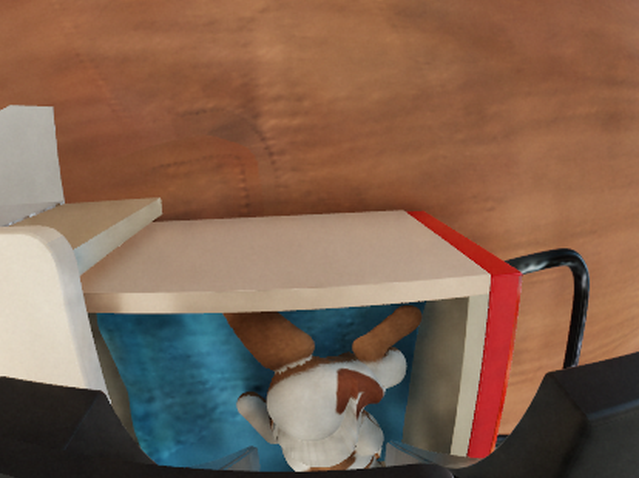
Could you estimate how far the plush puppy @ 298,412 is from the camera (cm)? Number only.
12.3
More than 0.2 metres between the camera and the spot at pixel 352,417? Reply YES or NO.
NO
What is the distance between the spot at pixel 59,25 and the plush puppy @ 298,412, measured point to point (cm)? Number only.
18.5
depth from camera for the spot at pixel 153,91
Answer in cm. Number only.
16.4
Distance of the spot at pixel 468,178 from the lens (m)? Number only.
0.185
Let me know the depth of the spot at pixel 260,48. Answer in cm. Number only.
16.4
